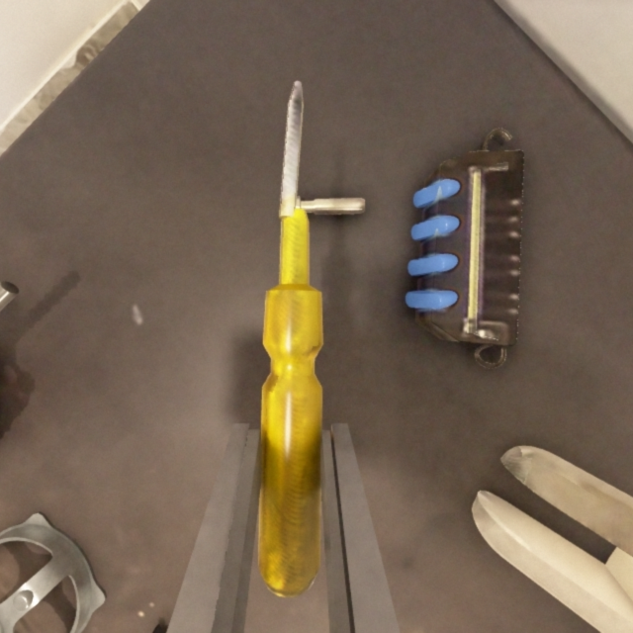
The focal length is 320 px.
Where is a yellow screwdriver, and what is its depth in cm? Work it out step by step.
Position in the image: (282, 539)
Edge pixels: (288, 597), (297, 81)
Size in the image = sqrt((297 - 288)^2 + (597 - 81)^2) = 516 px
Physical size ≈ 13.2 cm
Depth = focal length * physical size / size in the image = 320 * 13.2 / 516 = 8.2 cm
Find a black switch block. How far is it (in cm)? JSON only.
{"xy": [480, 255], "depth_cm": 14.4}
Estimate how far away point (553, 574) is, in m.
0.12
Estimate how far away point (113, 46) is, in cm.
17.7
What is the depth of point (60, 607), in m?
0.19
